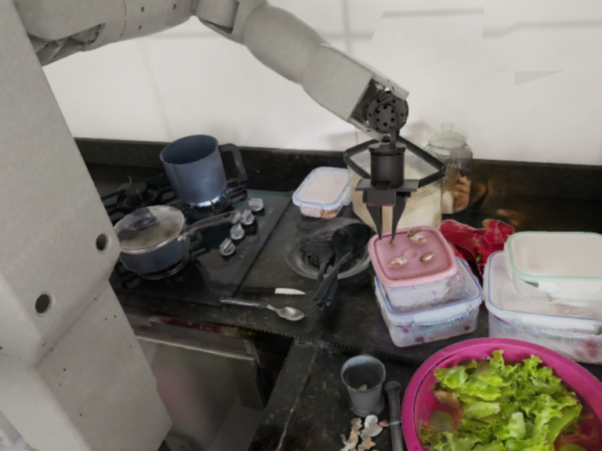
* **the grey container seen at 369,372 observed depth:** 929mm.
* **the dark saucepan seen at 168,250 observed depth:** 1161mm.
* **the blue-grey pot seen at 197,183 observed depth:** 1335mm.
